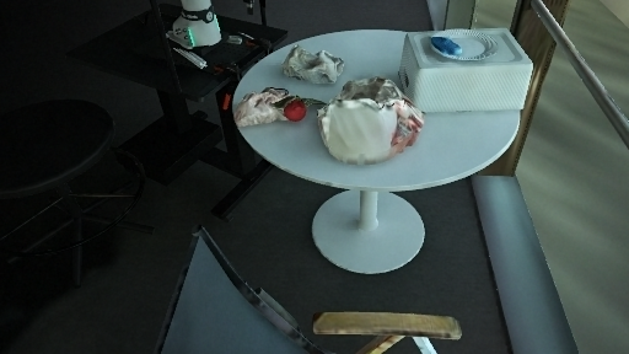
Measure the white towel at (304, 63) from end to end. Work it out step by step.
Physical size ~ 21.9 cm
Edges: (285, 59), (341, 72)
Size in the image = sqrt((341 - 285)**2 + (72 - 59)**2) = 57 px
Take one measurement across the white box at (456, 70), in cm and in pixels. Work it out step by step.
Physical size ~ 44.7 cm
Edges: (398, 73), (533, 68)
Size in the image = sqrt((533 - 398)**2 + (73 - 68)**2) = 135 px
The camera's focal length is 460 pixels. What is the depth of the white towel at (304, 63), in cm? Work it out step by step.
Depth = focal length * physical size / size in the image = 460 * 21.9 / 57 = 176.7 cm
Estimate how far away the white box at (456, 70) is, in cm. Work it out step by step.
Depth = focal length * physical size / size in the image = 460 * 44.7 / 135 = 152.3 cm
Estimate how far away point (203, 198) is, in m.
2.370
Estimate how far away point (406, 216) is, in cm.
218.8
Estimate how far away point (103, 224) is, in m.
2.156
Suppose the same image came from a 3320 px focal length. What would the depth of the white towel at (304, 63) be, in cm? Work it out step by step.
Depth = focal length * physical size / size in the image = 3320 * 21.9 / 57 = 1275.6 cm
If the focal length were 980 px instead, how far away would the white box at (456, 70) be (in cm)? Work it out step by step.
Depth = focal length * physical size / size in the image = 980 * 44.7 / 135 = 324.5 cm
